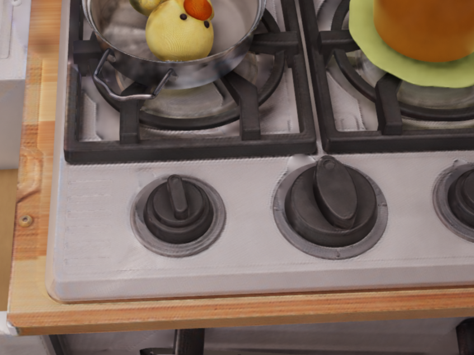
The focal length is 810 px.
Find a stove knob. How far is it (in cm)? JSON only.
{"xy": [344, 195], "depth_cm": 39.8}
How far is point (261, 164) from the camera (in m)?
0.43
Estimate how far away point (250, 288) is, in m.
0.40
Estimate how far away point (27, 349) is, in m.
0.43
